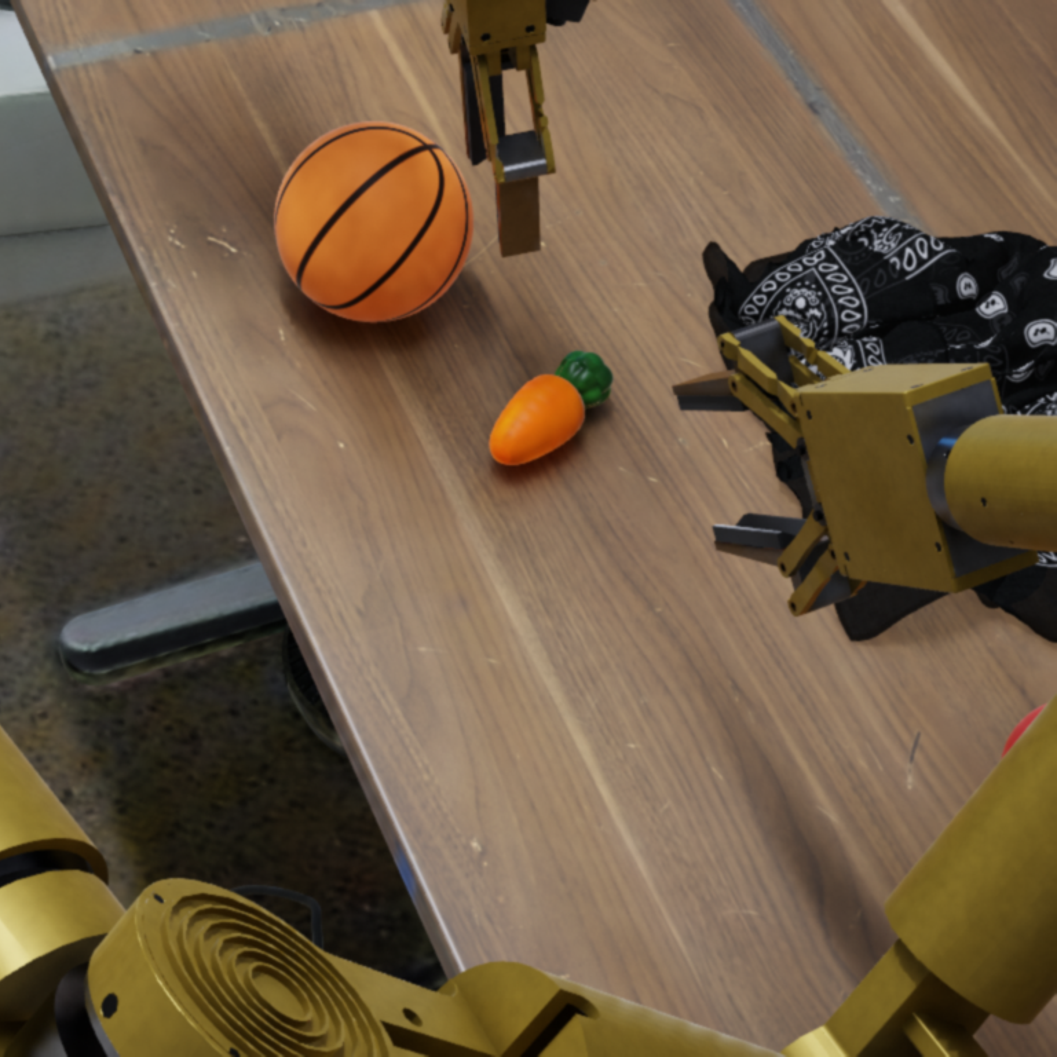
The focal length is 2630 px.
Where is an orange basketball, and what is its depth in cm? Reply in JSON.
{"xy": [361, 191], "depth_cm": 148.2}
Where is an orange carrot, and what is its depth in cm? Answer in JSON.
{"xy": [570, 392], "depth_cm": 148.9}
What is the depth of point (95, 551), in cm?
255.9
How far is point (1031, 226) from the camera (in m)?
1.652
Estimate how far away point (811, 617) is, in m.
1.443
